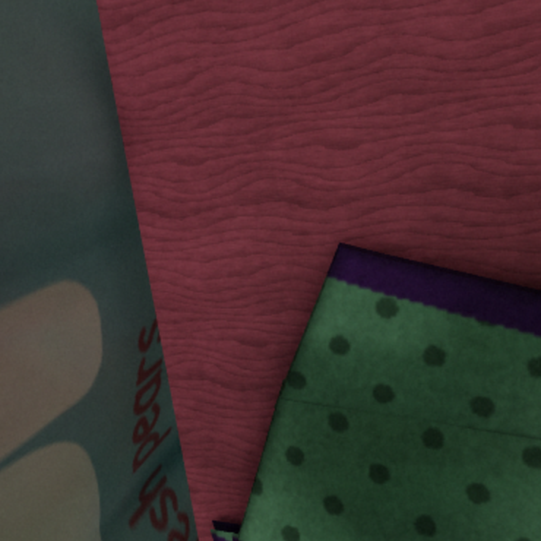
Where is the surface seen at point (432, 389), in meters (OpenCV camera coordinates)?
(0.062, 0.046, 0.183)

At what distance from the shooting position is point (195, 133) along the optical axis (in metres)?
0.20

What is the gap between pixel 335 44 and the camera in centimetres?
16.8

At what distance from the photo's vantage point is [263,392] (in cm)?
21.6

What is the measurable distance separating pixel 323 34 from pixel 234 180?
6.4 centimetres

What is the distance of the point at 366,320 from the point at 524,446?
7.3cm

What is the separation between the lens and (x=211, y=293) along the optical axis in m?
0.21

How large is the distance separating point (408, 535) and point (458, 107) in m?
0.17

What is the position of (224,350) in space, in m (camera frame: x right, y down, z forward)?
(-0.020, 0.036, 0.217)

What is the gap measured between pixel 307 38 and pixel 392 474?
17.1cm

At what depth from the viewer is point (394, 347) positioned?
18.4 cm

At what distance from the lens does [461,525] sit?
0.19 metres

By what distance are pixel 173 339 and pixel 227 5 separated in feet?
0.47

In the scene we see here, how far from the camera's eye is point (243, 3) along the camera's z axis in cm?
17.5

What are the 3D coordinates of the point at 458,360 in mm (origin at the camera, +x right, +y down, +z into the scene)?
(70, 33, 176)

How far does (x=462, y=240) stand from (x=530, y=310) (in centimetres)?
3.3

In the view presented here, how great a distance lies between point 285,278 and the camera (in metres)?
0.20

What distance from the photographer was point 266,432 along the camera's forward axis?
0.22m
